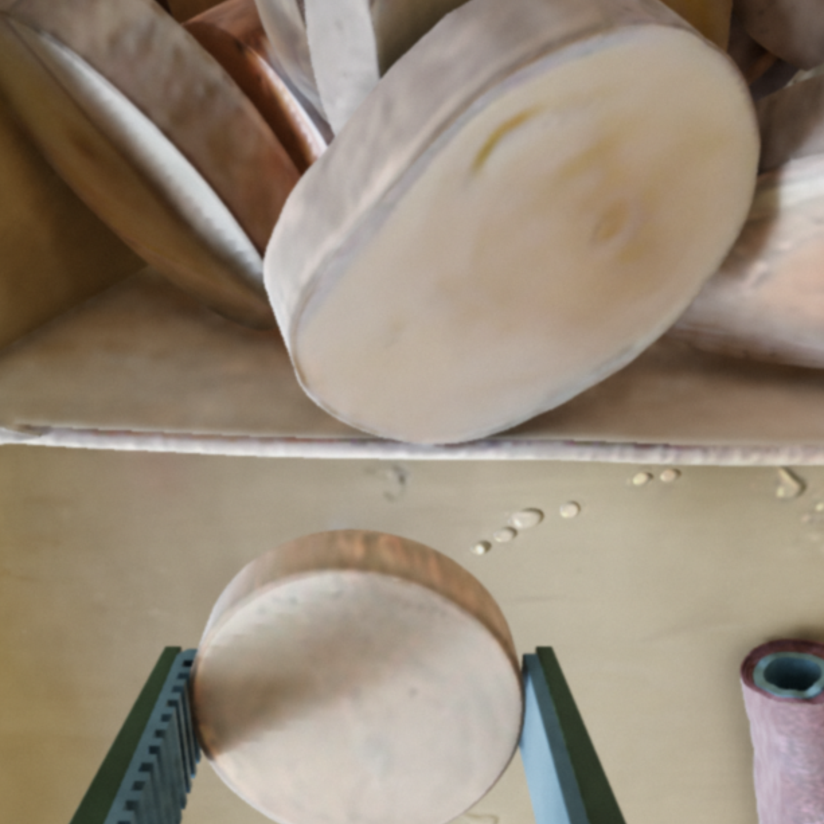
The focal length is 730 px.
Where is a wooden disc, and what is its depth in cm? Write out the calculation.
Location: (395, 723)
Endpoints: (189, 685), (525, 685)
Size in pixels = 525 − 189 = 336 px
Real size ≈ 6.9 cm
Depth = focal length × real size ÷ size in pixels = 730 × 6.9 ÷ 336 = 15.0 cm
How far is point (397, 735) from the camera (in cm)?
15.5
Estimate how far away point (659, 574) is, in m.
0.228
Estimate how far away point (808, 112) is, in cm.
10.6
